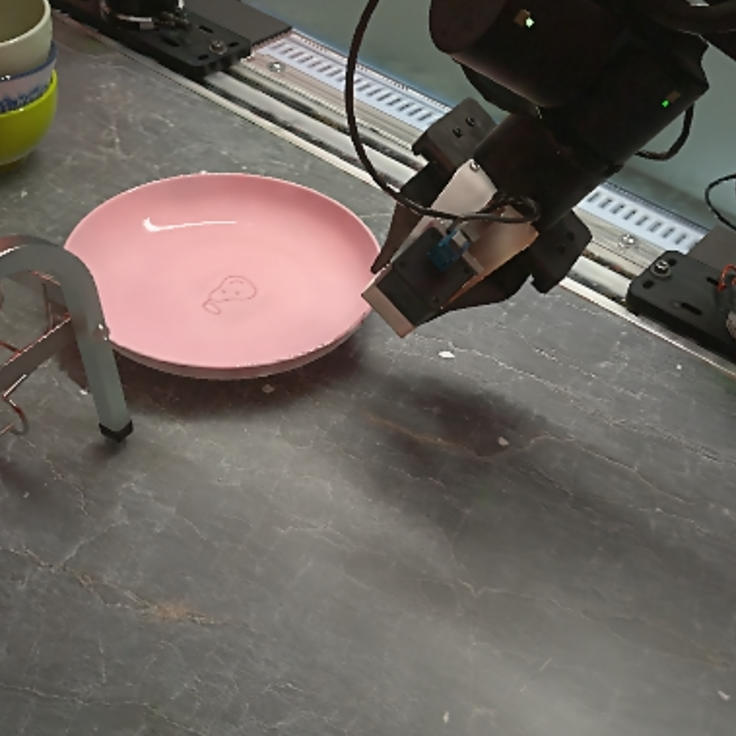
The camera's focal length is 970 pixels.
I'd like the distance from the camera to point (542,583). about 491 mm
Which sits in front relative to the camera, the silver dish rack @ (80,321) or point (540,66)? point (540,66)
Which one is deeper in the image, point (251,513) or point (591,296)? point (591,296)
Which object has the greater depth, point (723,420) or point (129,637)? point (723,420)
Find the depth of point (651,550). about 511 mm
